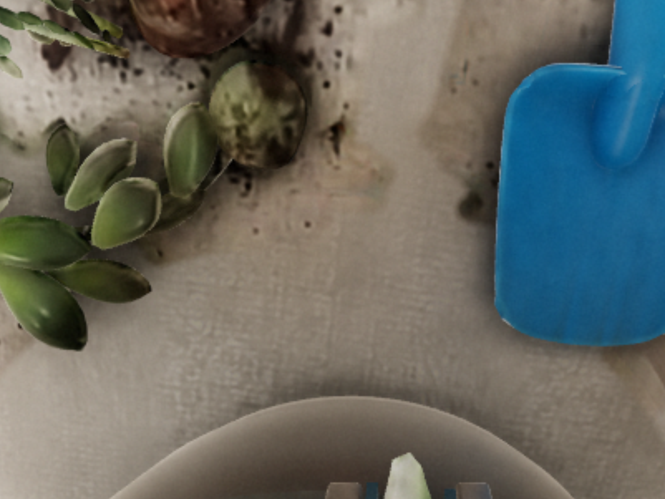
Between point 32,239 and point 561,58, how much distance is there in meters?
0.166

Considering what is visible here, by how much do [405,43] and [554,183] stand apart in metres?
0.062

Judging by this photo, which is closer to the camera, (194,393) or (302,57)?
(302,57)

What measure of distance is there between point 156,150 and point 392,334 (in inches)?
3.85

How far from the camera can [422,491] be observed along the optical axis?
0.137 metres

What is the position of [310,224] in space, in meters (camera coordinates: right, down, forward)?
(-0.007, -0.008, 0.271)

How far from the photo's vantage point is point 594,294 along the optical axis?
26.5 cm

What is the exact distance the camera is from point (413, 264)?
0.893 ft

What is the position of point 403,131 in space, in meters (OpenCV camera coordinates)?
(0.022, -0.036, 0.255)

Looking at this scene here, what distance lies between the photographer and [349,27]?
0.805ft

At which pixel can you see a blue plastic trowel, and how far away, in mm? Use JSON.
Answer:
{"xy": [616, 168], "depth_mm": 249}

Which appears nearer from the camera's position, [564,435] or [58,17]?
[58,17]

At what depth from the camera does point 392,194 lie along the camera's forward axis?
26.4 cm

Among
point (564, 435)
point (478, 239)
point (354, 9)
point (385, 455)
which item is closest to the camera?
point (385, 455)

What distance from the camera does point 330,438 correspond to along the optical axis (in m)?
0.229

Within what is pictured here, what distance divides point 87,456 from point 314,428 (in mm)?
119

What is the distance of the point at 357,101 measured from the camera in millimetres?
254

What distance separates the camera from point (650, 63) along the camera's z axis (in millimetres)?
225
